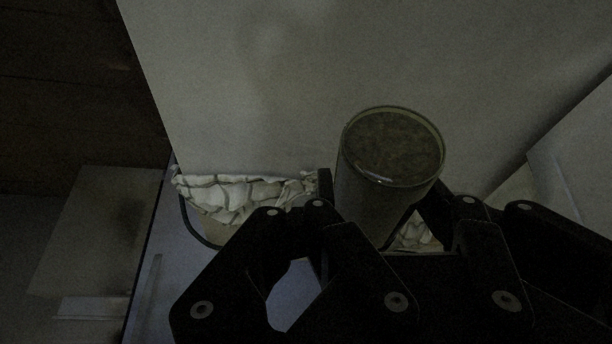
Q1. Determine whether the spot at pixel (211,339) is positioned farther from the camera than the glass container @ (378,145). (Y/N)
A1. N

Q2. Determine whether the spot at pixel (147,158) is positioned farther from the camera than the spot at pixel (269,52). (Y/N)
A2. Y

Q3. Determine whether the spot at pixel (252,338) is positioned farther from the camera than the spot at pixel (107,221). (Y/N)
A3. N

Q4. The spot at pixel (252,338) to the glass container @ (378,145), how far?
A4. 8.1 centimetres

Q5. Not the pixel distance, the real one: how far is the spot at pixel (269,52) from the spot at pixel (151,60)?
A5. 8.0 centimetres

Q6. What distance is the spot at pixel (242,52) from the camera at?
A6. 19.6 centimetres

Q7. Range to the spot at pixel (151,60)?
A7. 20.1 centimetres

Q8. how far apart the spot at pixel (242,52) and the spot at pixel (107,221)
A8. 176.5 centimetres

